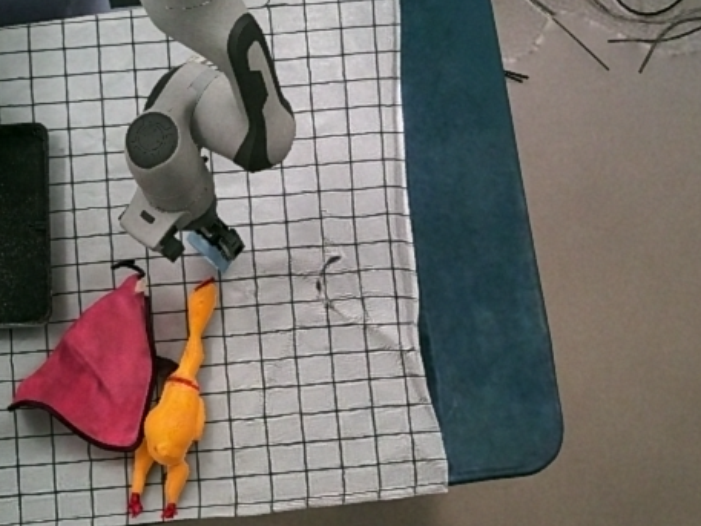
The depth at the orange rubber chicken located at (x=172, y=425) is 3.61 m.
Seen from the camera, the pink cloth located at (x=115, y=385) lies at a depth of 3.66 m.
Looking through the camera, the spot at (x=441, y=332) is about 3.71 m away.
By my estimate, the spot at (x=160, y=417) is 3.62 m from the camera.
